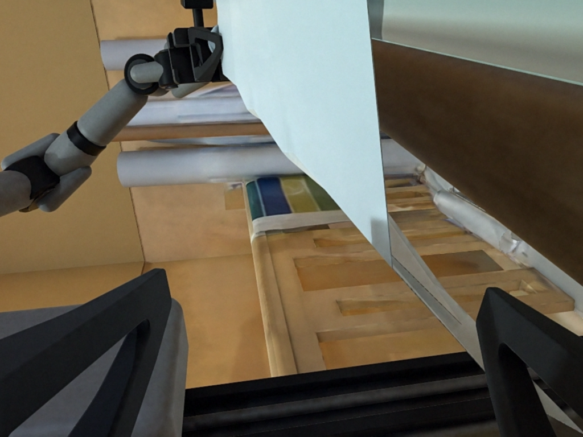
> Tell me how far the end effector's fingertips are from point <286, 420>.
39.3 centimetres
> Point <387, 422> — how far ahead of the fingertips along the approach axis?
17.4 centimetres
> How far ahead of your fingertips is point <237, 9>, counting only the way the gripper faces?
27.2 centimetres
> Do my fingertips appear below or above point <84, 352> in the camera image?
above
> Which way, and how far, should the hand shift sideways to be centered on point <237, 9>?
7.6 centimetres to the left
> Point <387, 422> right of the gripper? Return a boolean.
true
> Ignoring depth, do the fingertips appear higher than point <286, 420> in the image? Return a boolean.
true
